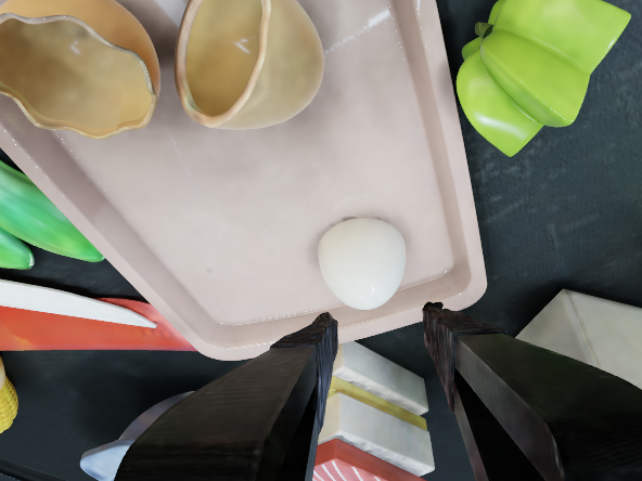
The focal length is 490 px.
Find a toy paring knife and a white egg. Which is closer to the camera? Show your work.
Toy paring knife: at (2, 295), depth ≈ 22.1 cm
White egg: at (357, 249), depth ≈ 19.8 cm
Comparison: 19.8 < 22.1
Answer: white egg
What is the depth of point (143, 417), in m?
0.270
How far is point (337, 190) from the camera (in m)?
0.198
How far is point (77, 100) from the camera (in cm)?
15.3
